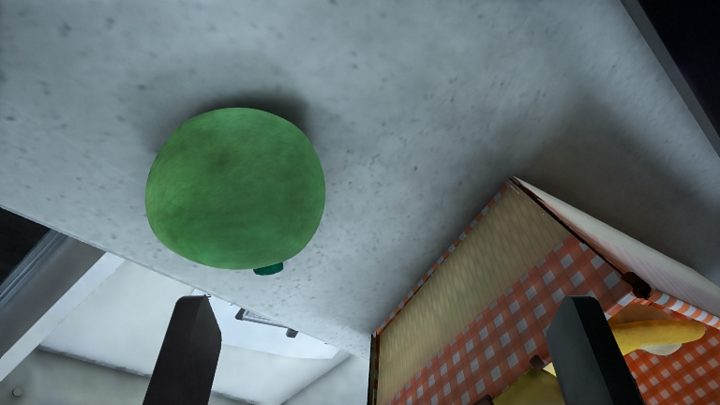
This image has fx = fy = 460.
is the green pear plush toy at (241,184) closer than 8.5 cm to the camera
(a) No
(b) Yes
(a) No
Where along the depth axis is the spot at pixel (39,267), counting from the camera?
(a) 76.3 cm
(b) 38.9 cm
(b) 38.9 cm
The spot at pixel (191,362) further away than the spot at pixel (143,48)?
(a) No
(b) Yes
(a) No
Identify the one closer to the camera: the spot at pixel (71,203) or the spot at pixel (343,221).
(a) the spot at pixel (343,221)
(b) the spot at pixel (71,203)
(b) the spot at pixel (71,203)
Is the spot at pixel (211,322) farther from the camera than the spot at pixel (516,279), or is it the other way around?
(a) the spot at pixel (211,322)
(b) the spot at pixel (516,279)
(b) the spot at pixel (516,279)
